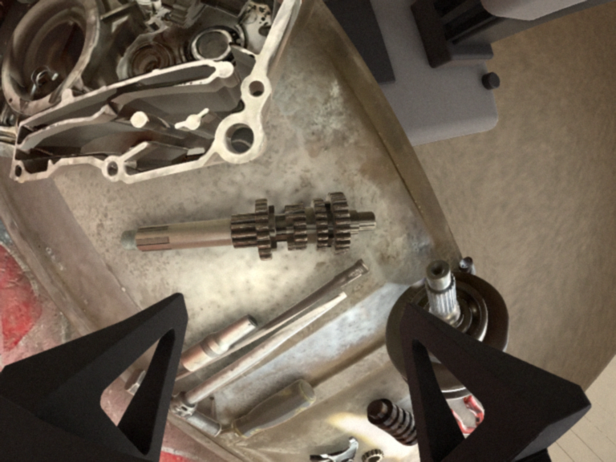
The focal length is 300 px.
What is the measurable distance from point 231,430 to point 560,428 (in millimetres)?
366

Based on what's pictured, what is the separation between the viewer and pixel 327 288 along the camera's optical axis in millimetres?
248

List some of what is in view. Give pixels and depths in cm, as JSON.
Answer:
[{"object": "long gear shaft", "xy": [322, 228], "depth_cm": 21.6}, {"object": "shift drum", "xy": [405, 435], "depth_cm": 30.5}, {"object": "deep socket", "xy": [232, 334], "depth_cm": 25.1}]

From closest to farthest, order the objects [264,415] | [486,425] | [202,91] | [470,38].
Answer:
[486,425]
[202,91]
[264,415]
[470,38]

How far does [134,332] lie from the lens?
0.232ft

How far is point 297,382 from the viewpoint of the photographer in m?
0.292

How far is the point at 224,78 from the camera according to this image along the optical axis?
0.123m

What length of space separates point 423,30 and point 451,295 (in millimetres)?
569

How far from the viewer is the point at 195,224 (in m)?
0.220

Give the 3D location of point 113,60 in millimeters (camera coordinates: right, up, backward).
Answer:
(-144, 126, -163)

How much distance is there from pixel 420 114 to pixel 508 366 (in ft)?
1.960

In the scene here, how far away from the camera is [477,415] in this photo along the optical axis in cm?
37.4

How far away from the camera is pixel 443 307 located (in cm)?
19.6

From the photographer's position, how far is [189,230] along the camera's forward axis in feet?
0.709

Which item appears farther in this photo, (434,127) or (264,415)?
(434,127)

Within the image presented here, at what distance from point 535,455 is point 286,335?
229 mm

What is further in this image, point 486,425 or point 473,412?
point 473,412

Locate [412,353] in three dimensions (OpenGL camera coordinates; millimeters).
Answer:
(39, -46, -101)
